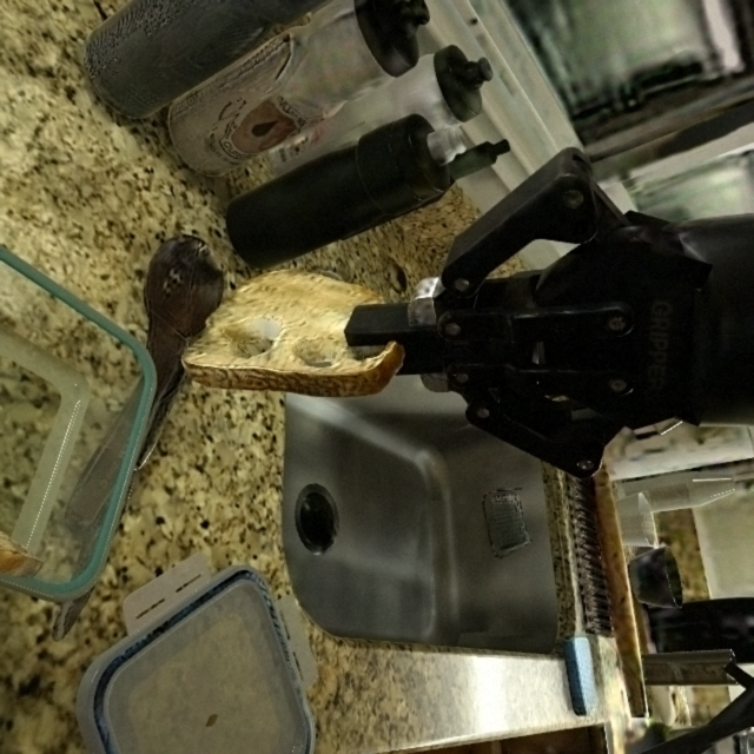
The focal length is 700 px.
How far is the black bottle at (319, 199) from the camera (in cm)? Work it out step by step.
True size ≈ 7.0 cm
Edge pixels: (304, 162), (337, 240)
Apparent size = √((337 − 304)² + (240 − 162)²) = 85 px
Depth = focal length × true size / apparent size = 700 × 7.0 / 85 = 57.6 cm
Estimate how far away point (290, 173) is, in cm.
60.3
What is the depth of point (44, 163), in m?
0.489
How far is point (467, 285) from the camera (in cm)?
24.6
